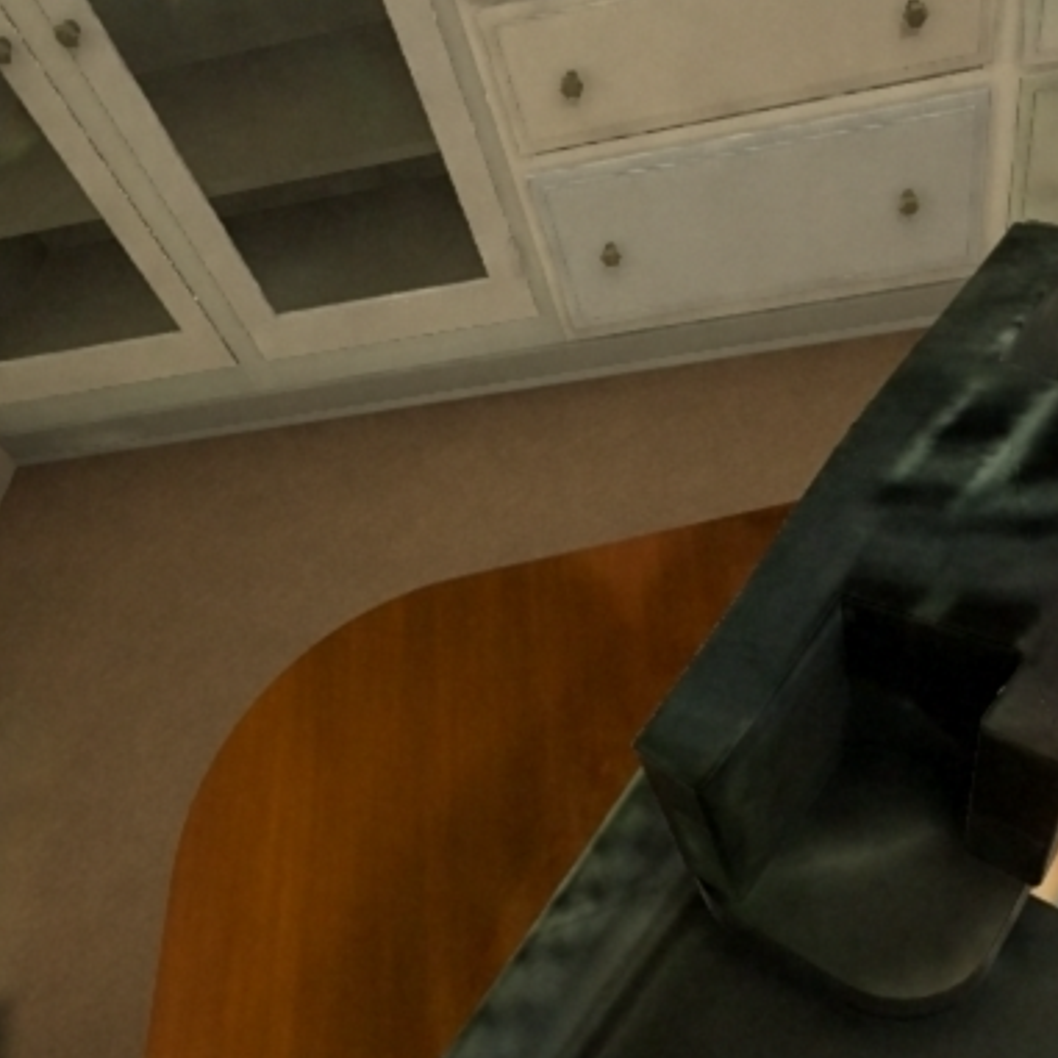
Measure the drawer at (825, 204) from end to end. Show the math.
Real span ≈ 63.5 cm
Edge pixels: (552, 256), (985, 174)
Span in the image = √((985 - 552)² + (256 - 174)²) = 441 px
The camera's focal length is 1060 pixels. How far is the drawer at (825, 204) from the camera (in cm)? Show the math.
Depth = focal length × real span / span in the image = 1060 × 63.5 / 441 = 152.6 cm
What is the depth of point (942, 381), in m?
0.139
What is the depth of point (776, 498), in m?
1.576
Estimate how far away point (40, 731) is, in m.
1.627
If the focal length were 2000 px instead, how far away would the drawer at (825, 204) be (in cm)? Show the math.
Depth = focal length × real span / span in the image = 2000 × 63.5 / 441 = 288.0 cm
